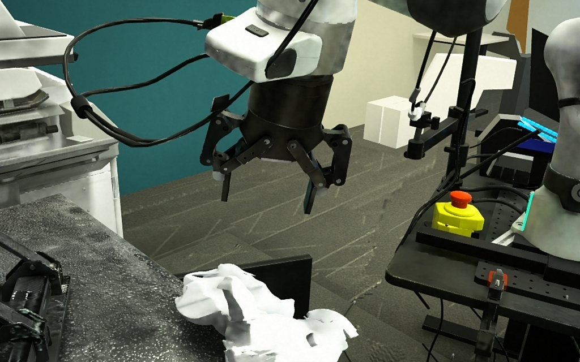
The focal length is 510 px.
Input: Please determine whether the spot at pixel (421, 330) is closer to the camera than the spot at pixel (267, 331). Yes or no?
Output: No
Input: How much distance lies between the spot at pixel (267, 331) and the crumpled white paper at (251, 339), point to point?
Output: About 0.018 m
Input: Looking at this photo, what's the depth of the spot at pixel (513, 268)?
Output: About 0.894 m
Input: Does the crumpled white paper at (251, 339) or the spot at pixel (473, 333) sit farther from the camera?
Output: The spot at pixel (473, 333)
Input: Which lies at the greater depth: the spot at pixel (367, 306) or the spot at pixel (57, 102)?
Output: The spot at pixel (367, 306)
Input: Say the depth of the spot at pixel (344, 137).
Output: About 0.503 m
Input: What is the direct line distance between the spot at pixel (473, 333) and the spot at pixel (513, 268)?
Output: About 1.075 m
